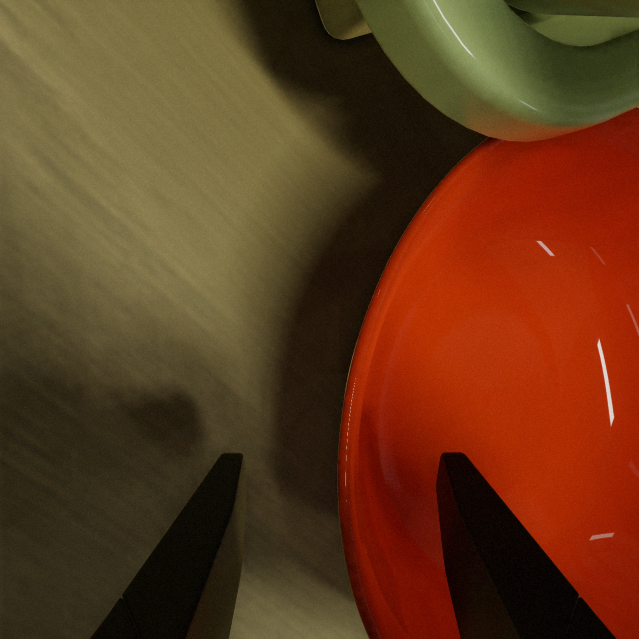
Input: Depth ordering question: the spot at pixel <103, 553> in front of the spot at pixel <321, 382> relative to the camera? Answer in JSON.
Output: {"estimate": true}
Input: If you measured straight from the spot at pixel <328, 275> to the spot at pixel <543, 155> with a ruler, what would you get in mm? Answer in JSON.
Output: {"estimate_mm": 58}
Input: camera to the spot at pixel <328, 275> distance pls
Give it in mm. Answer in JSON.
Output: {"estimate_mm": 161}
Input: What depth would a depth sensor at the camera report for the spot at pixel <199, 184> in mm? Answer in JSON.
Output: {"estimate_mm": 143}
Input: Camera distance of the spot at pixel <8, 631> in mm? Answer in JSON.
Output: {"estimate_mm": 129}
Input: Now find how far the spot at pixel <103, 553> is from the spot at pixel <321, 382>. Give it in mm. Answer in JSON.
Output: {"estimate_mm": 64}
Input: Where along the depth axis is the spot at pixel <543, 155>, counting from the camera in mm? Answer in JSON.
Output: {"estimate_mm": 145}
